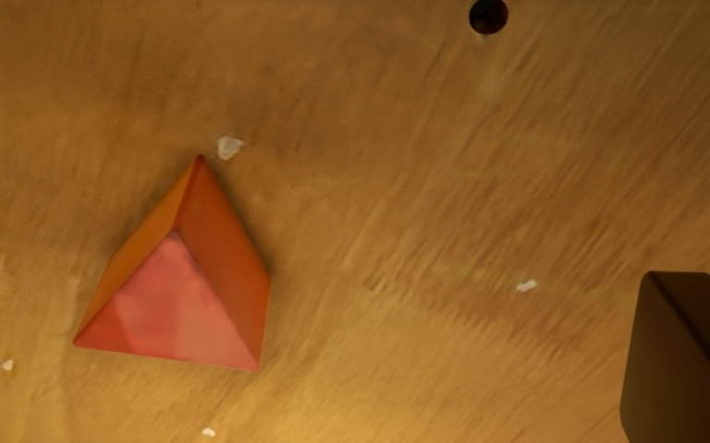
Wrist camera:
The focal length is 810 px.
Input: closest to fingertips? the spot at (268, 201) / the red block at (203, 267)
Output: red block at (203, 267)
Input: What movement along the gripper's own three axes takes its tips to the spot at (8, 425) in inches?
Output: 4.3 to the left / 4.9 down / 5.0 forward
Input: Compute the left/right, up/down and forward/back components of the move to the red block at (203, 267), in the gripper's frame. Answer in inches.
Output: 1.1 to the left / 1.5 down / 3.0 forward
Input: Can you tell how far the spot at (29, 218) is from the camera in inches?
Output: 9.1
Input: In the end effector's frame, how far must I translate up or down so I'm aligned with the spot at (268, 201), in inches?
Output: 1.4 down
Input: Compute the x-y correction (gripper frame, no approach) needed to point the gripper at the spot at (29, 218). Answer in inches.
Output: 3.3 to the left / 1.6 down
